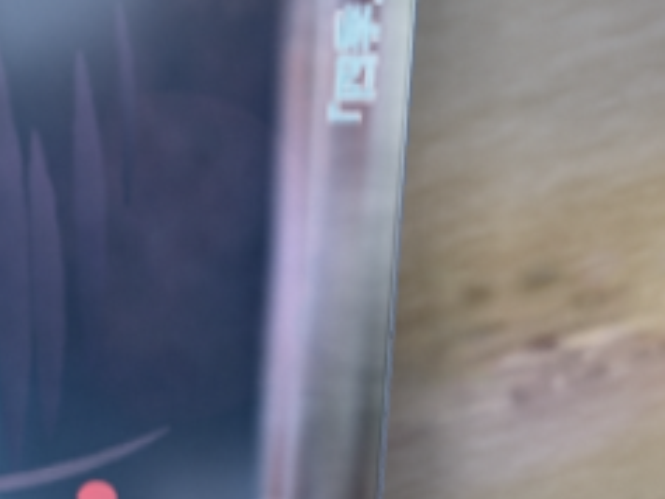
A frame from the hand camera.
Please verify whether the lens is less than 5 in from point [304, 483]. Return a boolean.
True
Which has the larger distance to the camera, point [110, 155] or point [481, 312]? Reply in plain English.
As for point [110, 155] and point [481, 312], the farther away is point [481, 312].
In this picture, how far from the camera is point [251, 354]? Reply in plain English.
Point [251, 354] sits 3.5 in from the camera.
